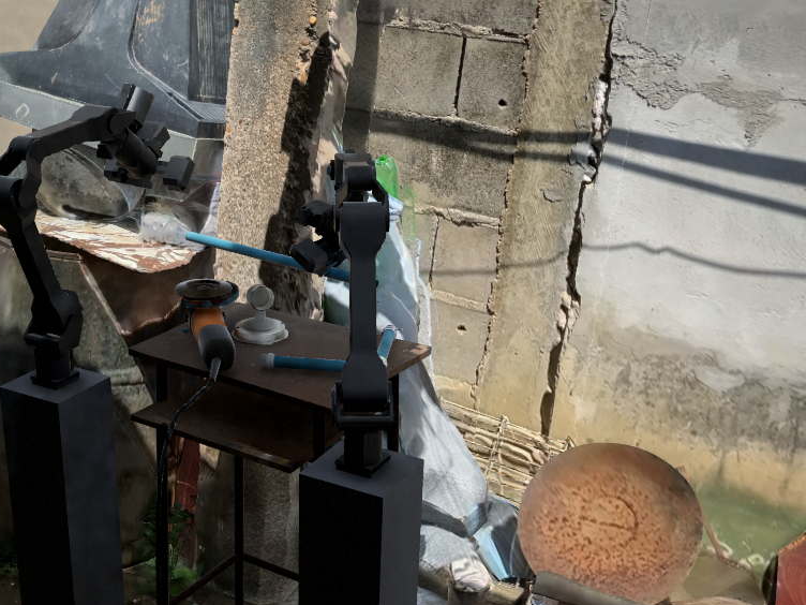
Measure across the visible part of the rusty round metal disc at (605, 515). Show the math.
Actual size ≈ 38.5 cm
Opposite edges: (523, 493), (701, 542)
Apparent size = √((701 − 523)² + (542 − 493)²) = 185 px
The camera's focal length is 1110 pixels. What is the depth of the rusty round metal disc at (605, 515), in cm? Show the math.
Depth = focal length × actual size / apparent size = 1110 × 38.5 / 185 = 231.0 cm
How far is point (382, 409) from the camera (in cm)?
163.9
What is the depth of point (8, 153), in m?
1.814
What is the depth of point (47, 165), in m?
2.552
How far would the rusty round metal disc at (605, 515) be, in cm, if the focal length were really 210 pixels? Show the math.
Depth = focal length × actual size / apparent size = 210 × 38.5 / 185 = 43.7 cm
